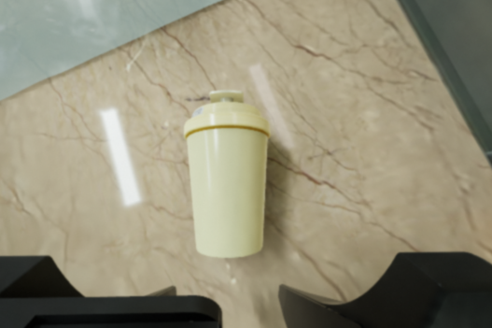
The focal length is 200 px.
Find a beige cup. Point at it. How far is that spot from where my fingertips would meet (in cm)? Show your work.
Where the fingertips would meet: at (228, 290), depth ≈ 14.1 cm
Beige cup: at (237, 182), depth ≈ 17.0 cm
Ahead = object depth - fingertip depth = 17.0 - 14.1 = 2.9 cm
Right of the fingertips ≈ 0.7 cm
Down from the fingertips ≈ -7.6 cm
Total distance = √(ahead² + right² + down²) = √(2.9² + 0.7² + (-7.6)²) = 8.2 cm
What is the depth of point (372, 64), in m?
0.281
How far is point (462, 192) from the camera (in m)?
0.249
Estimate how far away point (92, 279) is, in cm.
22.6
